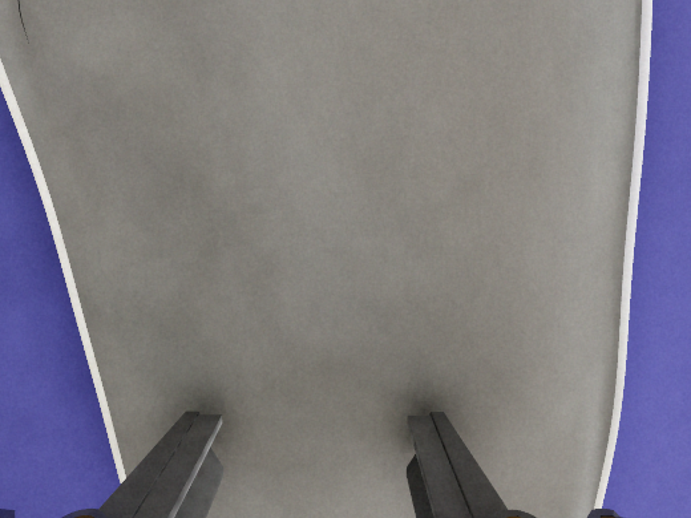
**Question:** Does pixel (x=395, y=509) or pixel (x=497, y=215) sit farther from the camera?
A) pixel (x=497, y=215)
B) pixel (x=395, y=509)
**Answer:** B

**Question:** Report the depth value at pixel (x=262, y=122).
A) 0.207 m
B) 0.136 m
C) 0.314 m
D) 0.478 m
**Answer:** B

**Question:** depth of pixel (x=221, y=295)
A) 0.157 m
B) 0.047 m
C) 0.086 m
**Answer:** A

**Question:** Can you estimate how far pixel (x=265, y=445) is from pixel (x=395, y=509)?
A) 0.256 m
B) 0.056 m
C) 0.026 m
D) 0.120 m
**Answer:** B

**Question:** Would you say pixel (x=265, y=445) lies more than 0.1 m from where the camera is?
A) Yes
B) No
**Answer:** A

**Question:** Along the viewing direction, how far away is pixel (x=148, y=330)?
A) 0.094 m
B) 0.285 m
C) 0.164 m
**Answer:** C

